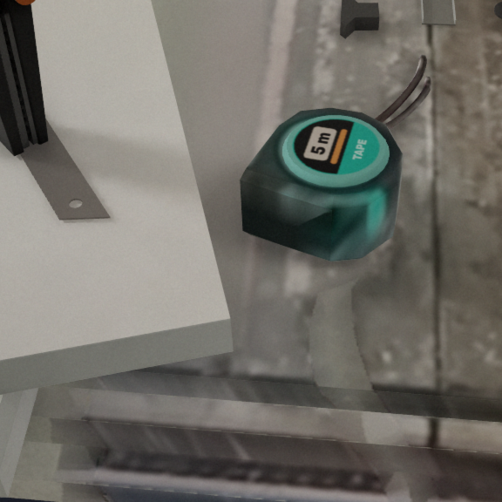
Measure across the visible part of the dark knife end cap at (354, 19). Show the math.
Physical size ≈ 2.2 cm
Edge pixels: (340, 19), (379, 19)
Apparent size = 379 − 340 = 39 px
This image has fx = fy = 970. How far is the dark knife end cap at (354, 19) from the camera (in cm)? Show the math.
Depth = focal length × physical size ÷ apparent size = 970 × 2.2 ÷ 39 = 54.7 cm
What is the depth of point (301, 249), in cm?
43.3
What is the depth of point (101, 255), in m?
0.364
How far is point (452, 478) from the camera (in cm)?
38.5
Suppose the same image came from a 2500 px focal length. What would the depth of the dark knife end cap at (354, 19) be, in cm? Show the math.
Depth = focal length × physical size ÷ apparent size = 2500 × 2.2 ÷ 39 = 141.0 cm
